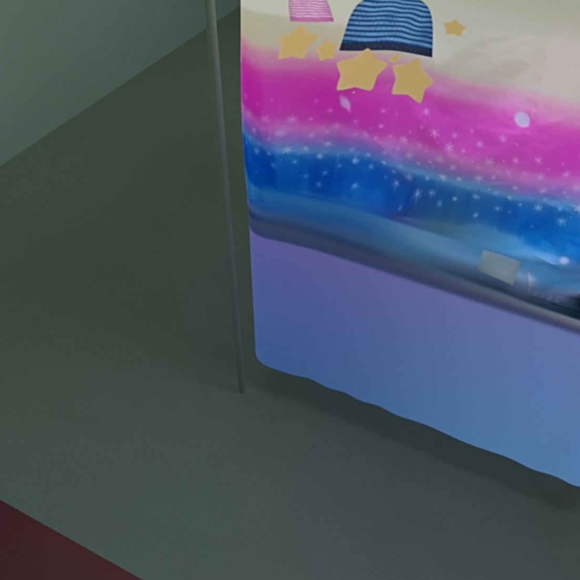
**How far is the surface at (506, 275) from where the picture was taken? [cm]**
136 cm

**Depth to the surface at (481, 269), please. [cm]**
139 cm

**Compute the depth of the surface at (484, 250) in camera coordinates. [cm]**
135 cm

**How far off is the surface at (484, 250) from the surface at (506, 275)? [cm]**
7 cm

**What's the range from the camera to the surface at (481, 262)? [cm]**
138 cm

